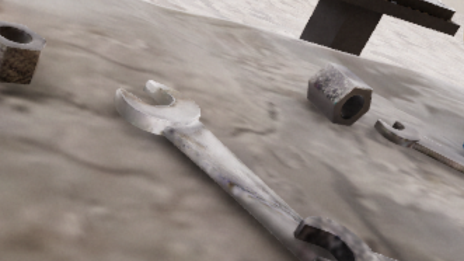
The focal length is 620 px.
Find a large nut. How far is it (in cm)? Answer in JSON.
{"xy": [339, 89], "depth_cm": 26.1}
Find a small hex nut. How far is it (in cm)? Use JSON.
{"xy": [18, 55], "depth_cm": 17.4}
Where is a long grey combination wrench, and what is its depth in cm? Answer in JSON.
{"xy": [180, 121], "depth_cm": 19.0}
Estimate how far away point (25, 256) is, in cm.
12.7
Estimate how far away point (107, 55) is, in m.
0.22
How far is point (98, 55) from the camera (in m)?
0.22
